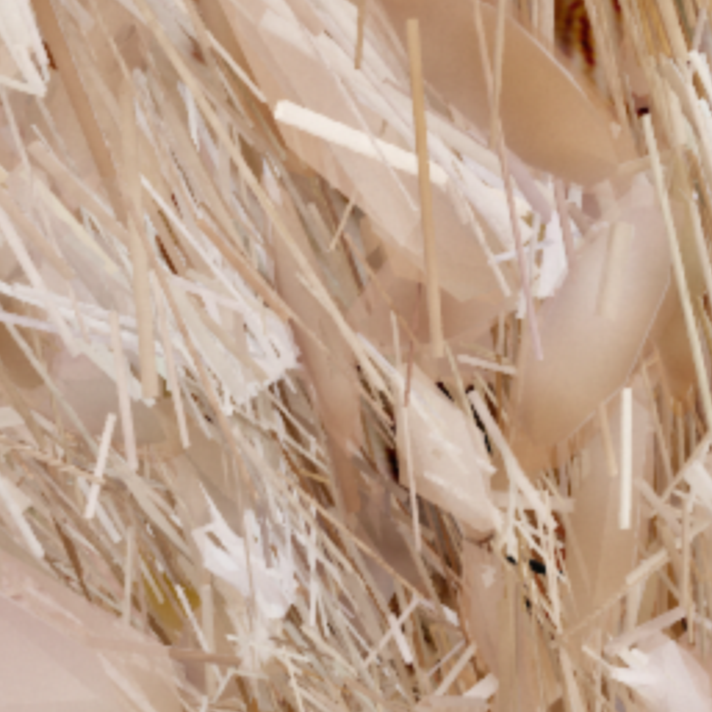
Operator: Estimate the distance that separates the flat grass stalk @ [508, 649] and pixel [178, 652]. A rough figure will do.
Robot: Around 6 centimetres
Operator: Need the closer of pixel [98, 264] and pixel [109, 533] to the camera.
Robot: Pixel [98, 264]
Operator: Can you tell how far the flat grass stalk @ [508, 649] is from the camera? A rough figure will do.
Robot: Around 11 centimetres
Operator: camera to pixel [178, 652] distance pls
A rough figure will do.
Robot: Around 8 centimetres
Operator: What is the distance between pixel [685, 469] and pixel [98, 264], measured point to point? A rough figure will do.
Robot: Around 8 centimetres
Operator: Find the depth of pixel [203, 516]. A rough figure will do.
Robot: Around 12 centimetres
